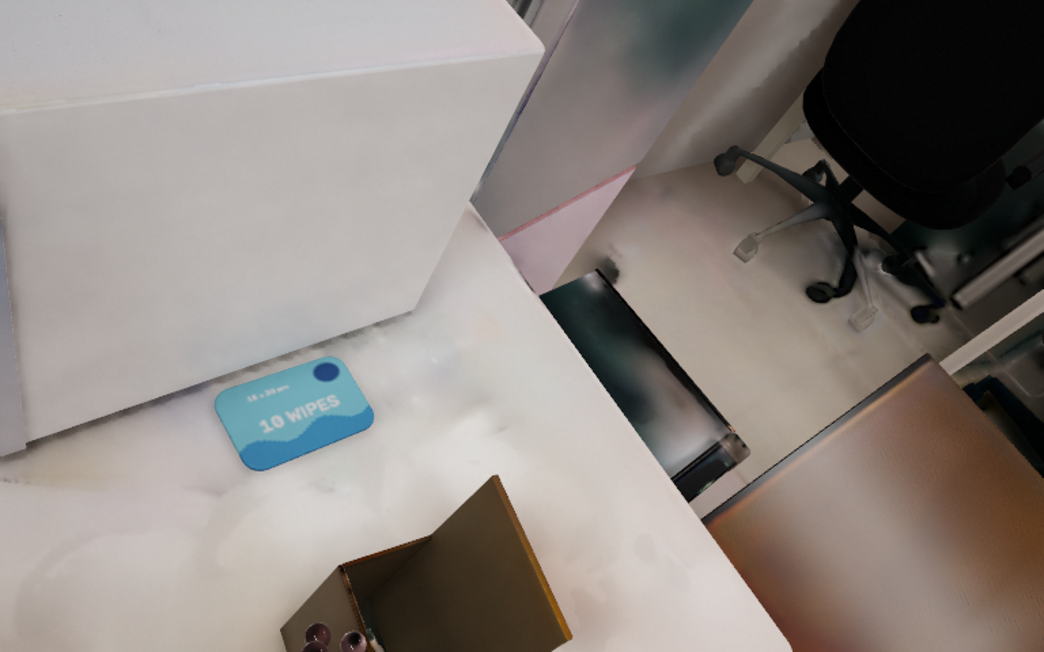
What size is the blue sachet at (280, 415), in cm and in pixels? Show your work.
Physical span ≈ 9.4 cm
Endpoints: (228, 437), (357, 384)
Apparent span = sqrt((357 - 228)^2 + (437 - 384)^2) = 139 px
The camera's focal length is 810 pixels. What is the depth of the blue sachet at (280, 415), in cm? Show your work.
Depth = focal length * physical span / apparent span = 810 * 9.4 / 139 = 54.8 cm
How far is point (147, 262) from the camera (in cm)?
38.8
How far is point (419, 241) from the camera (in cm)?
53.3
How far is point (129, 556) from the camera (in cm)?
45.2
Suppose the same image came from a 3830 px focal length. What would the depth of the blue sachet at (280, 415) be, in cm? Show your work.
Depth = focal length * physical span / apparent span = 3830 * 9.4 / 139 = 259.0 cm
